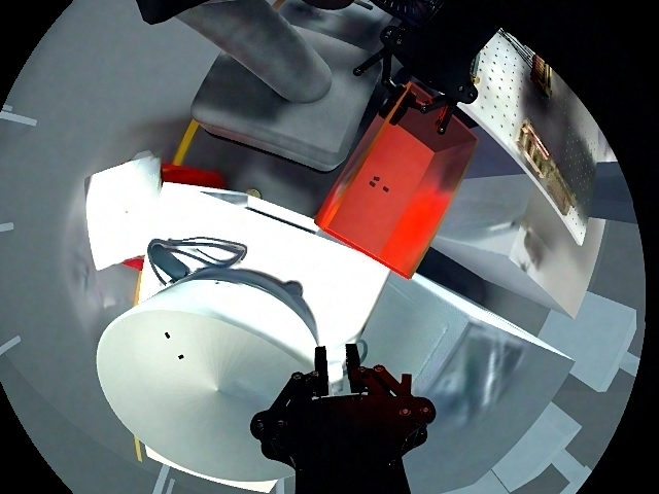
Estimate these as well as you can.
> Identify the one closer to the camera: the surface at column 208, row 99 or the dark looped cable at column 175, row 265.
the dark looped cable at column 175, row 265
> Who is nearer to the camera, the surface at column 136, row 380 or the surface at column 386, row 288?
the surface at column 136, row 380
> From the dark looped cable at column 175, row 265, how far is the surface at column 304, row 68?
0.587 m
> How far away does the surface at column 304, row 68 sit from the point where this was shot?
0.540 m
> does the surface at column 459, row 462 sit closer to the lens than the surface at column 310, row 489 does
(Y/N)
N
